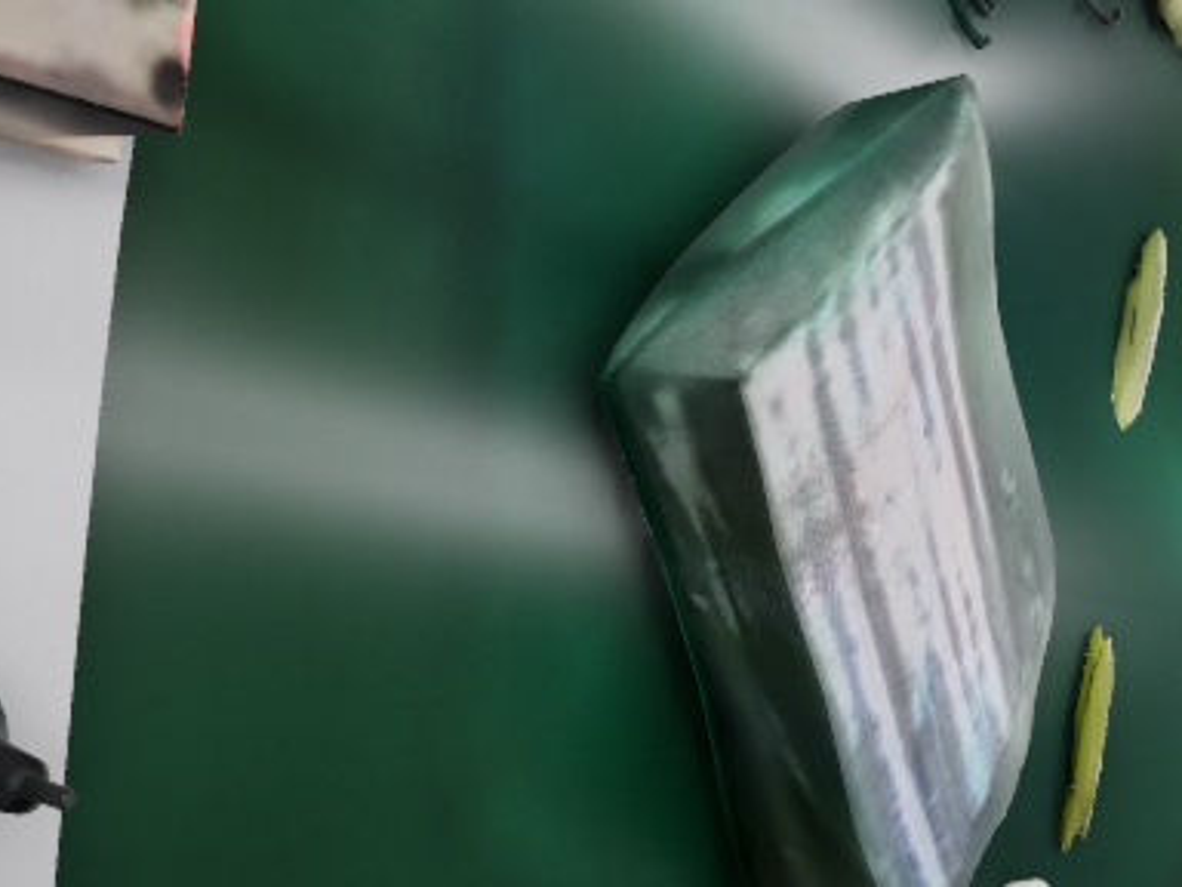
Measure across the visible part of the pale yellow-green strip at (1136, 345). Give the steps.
Real size ≈ 8.6 cm
Opposite edges: (1121, 431), (1157, 227)
Size in pixels = √((1157 − 1121)² + (431 − 227)²) = 207 px
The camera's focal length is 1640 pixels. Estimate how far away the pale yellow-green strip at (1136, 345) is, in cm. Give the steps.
Depth = focal length × real size ÷ size in pixels = 1640 × 8.6 ÷ 207 = 68.1 cm
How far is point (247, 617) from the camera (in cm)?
29.3
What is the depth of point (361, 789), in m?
0.32
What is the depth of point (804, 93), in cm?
44.2
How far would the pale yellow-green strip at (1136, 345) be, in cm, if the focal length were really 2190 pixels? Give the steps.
Depth = focal length × real size ÷ size in pixels = 2190 × 8.6 ÷ 207 = 91.0 cm
